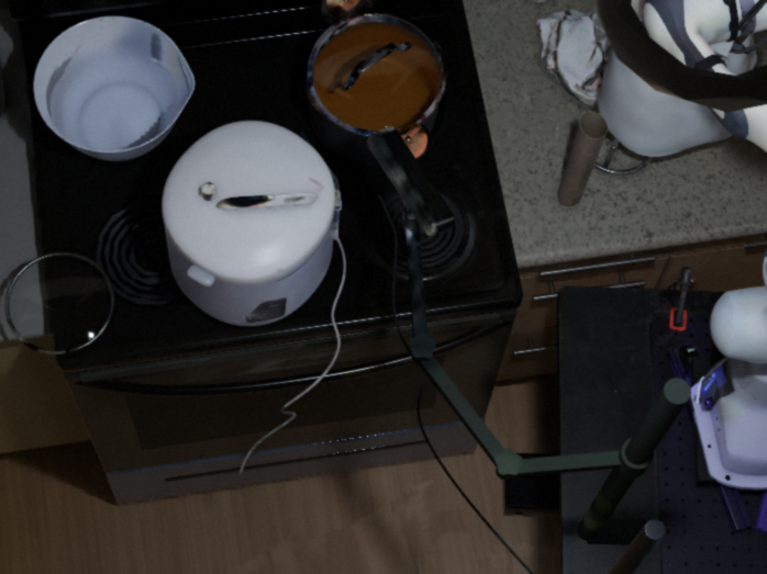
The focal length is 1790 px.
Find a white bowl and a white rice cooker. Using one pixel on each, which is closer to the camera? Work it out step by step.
White bowl: pixel (120, 63), depth ≈ 302.1 cm
White rice cooker: pixel (236, 250), depth ≈ 267.0 cm
Depths: 267.0 < 302.1
Answer: white rice cooker
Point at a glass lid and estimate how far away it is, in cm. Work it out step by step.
Position in the image: (69, 300)
Edges: (4, 302), (114, 302)
Size in pixels = 114 − 4 = 110 px
Real size ≈ 17.6 cm
Depth = focal length × real size / size in pixels = 1790 × 17.6 / 110 = 286.4 cm
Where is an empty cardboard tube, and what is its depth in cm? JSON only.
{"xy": [576, 166], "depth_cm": 288.5}
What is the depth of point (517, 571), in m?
3.681
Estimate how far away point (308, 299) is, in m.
2.919
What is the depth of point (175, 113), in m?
2.961
